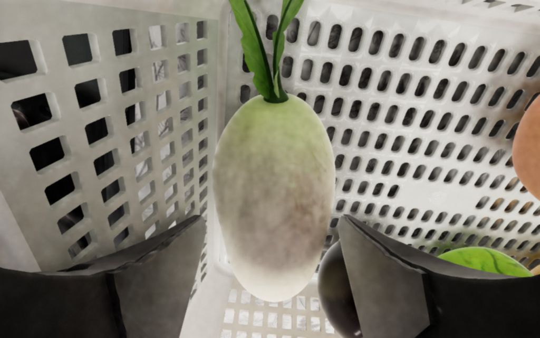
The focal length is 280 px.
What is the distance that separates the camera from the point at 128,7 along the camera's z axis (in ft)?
0.237

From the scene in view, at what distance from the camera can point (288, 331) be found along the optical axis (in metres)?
0.196

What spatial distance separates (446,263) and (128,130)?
3.99 inches

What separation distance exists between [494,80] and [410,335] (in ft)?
0.408

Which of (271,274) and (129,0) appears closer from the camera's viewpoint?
(129,0)

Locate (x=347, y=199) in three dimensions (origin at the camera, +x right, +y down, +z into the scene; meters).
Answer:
(0.049, 0.019, 0.175)

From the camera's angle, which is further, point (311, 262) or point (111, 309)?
point (311, 262)

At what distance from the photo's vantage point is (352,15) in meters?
0.119

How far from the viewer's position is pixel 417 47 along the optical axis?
0.133 m

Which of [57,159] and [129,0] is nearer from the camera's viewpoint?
[129,0]

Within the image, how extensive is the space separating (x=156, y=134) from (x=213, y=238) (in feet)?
0.363

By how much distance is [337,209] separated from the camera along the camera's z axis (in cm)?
19.0

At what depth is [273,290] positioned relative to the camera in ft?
0.463

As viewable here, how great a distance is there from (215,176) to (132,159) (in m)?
0.036

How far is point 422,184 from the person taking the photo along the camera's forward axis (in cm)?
16.7

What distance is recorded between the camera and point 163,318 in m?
0.098

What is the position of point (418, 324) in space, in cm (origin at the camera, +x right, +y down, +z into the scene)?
(3.9, 4.0, 7.2)
